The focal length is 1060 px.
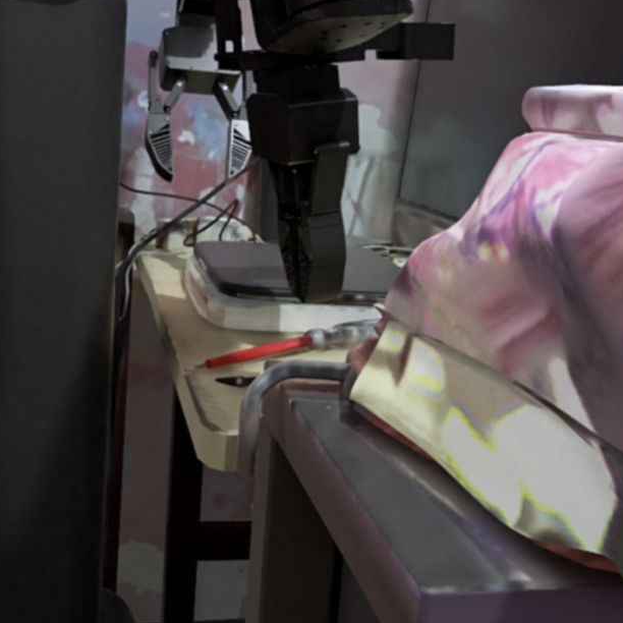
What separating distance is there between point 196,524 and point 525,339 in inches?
41.14

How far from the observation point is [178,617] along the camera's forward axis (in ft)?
4.60

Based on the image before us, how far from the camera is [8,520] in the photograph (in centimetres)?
74.8

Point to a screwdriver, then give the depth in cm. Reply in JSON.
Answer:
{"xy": [312, 343], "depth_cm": 79.7}

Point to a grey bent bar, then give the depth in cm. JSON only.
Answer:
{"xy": [247, 404], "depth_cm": 52.0}

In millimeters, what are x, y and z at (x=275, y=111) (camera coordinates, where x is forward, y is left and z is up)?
(730, 25, 138)

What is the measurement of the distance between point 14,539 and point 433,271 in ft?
1.40

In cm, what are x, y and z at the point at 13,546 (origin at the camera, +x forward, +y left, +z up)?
(75.3, 21.0, -16.6)

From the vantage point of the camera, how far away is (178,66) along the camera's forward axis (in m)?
1.02

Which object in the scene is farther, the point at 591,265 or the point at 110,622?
the point at 110,622

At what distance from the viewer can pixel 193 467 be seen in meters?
1.36

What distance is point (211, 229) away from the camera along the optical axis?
4.196ft

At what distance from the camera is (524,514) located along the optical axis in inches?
13.62

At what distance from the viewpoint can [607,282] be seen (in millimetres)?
329

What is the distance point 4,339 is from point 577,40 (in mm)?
581

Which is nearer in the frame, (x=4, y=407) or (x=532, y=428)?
(x=532, y=428)

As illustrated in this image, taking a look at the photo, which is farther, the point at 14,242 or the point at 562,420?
the point at 14,242

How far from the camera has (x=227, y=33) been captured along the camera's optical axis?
72.2 centimetres

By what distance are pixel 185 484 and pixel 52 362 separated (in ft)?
2.17
